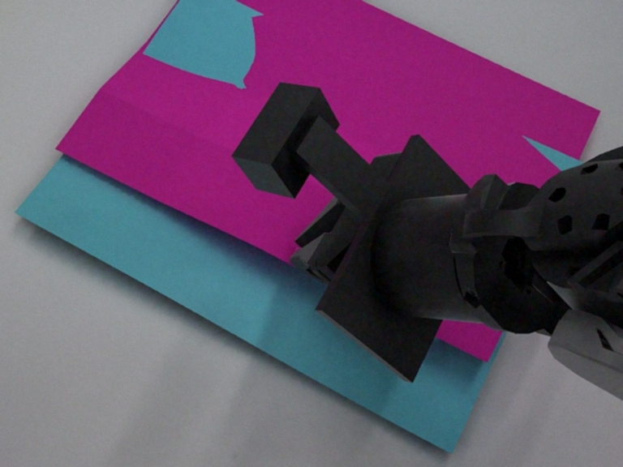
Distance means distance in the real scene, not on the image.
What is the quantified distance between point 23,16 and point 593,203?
449mm

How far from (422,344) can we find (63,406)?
217 mm

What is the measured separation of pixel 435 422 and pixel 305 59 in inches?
10.27

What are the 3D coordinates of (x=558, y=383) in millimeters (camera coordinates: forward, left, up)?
(438, -148, -90)

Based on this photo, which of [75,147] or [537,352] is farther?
[75,147]

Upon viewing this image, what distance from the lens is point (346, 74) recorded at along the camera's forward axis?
51.2cm

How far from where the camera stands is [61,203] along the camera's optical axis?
464 mm

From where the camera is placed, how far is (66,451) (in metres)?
0.419

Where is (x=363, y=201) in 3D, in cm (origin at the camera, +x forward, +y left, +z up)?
(32.0, -2.3, 1.4)

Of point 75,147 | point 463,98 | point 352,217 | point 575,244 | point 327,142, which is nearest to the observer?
point 575,244

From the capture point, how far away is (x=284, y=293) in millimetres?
452

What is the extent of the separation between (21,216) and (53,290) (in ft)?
0.169

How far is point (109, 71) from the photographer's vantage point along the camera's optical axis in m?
0.517

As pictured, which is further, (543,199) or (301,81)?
(301,81)

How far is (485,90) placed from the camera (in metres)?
0.512

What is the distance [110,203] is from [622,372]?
1.098 ft

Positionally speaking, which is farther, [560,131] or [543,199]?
[560,131]

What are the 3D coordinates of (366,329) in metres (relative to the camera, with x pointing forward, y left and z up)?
(0.337, -0.025, -0.044)

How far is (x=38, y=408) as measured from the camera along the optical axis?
16.85 inches

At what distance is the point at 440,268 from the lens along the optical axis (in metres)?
0.302

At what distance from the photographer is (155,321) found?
449mm

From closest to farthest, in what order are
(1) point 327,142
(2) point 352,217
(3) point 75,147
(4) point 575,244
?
1. (4) point 575,244
2. (1) point 327,142
3. (2) point 352,217
4. (3) point 75,147

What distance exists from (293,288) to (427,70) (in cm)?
18.7
